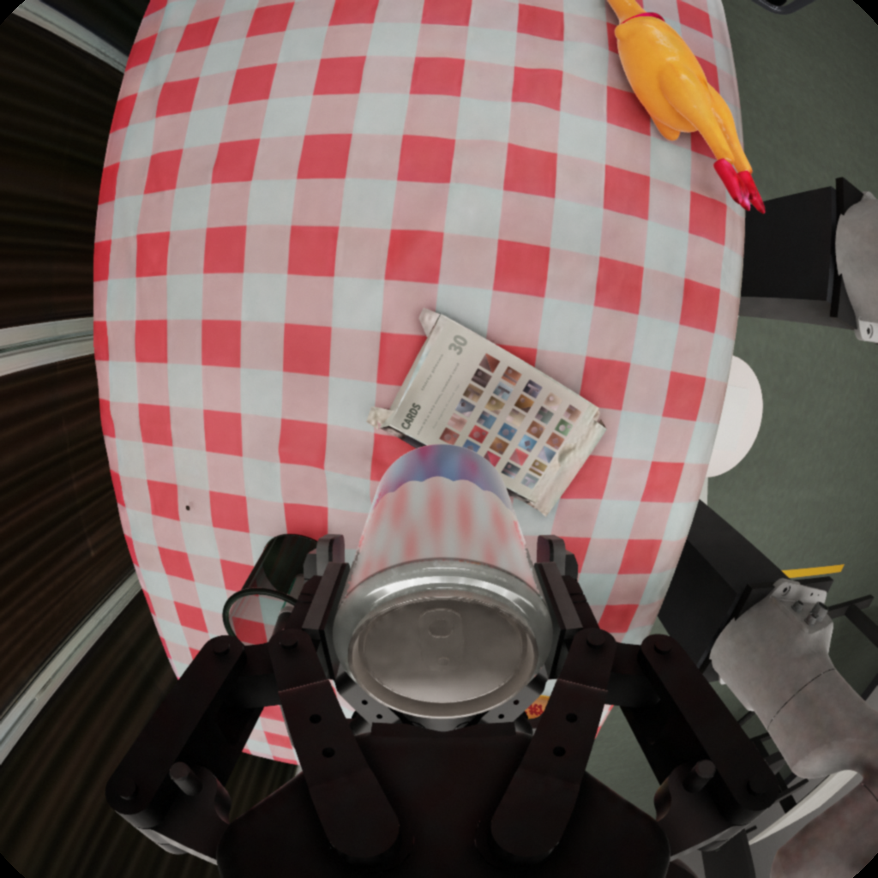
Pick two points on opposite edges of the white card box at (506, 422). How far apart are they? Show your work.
Real size ≈ 16.1 cm
Opposite edges: (409, 371), (583, 463)
Size in the image = √((583 - 409)² + (463 - 371)²) = 197 px
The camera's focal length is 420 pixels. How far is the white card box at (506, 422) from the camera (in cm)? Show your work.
Distance = focal length × real size / size in the image = 420 × 16.1 / 197 = 34.3 cm
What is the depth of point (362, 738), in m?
0.07
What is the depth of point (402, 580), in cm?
10.0
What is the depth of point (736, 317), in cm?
30.2
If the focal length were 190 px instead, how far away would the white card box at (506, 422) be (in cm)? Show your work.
Distance = focal length × real size / size in the image = 190 × 16.1 / 197 = 15.5 cm
